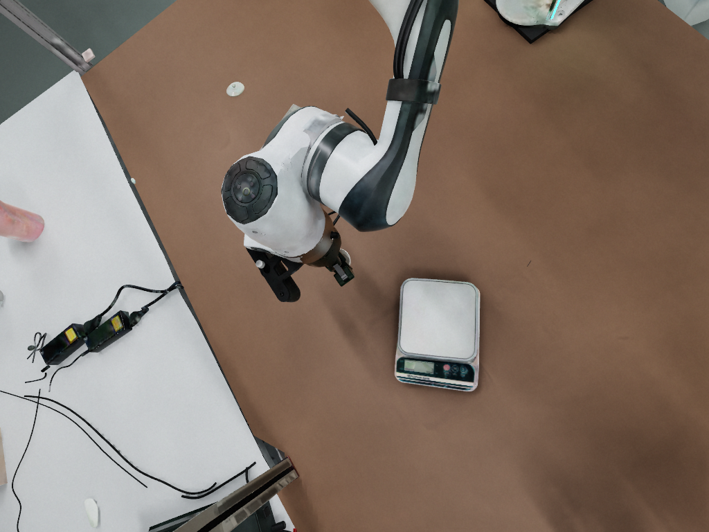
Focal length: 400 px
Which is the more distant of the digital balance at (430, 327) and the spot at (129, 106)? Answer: spot at (129, 106)
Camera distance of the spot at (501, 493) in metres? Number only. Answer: 0.697
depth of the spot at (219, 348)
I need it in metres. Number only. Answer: 0.867
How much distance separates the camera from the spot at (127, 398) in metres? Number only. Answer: 0.890
